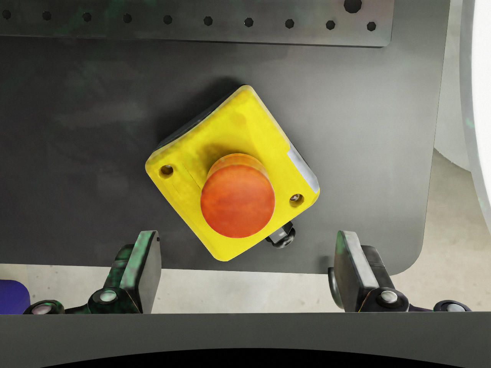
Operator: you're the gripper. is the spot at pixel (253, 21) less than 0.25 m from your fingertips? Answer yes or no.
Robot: yes
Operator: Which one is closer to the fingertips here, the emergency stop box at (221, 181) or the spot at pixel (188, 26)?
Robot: the emergency stop box at (221, 181)
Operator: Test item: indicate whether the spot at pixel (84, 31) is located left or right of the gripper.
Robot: left
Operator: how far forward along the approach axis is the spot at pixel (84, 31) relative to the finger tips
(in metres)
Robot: 0.142 m
